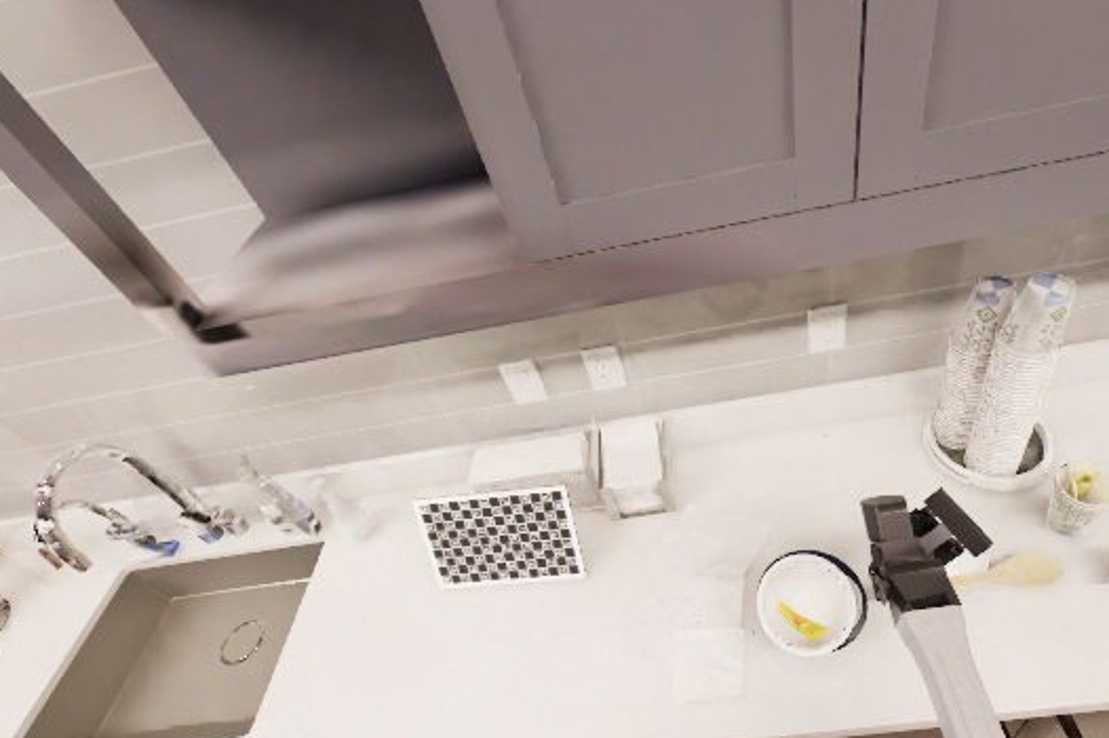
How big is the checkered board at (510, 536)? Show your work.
Actual size ≈ 30.5 cm
Edges: (426, 545), (575, 530)
Apparent size = √((575 − 426)² + (545 − 530)²) = 150 px
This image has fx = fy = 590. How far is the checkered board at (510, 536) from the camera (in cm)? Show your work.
Depth = focal length × actual size / apparent size = 590 × 30.5 / 150 = 120.0 cm
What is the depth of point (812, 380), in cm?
125.2
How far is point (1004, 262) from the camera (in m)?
1.067
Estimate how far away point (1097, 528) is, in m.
1.042
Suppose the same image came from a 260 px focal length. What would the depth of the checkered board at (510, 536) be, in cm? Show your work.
Depth = focal length × actual size / apparent size = 260 × 30.5 / 150 = 52.9 cm
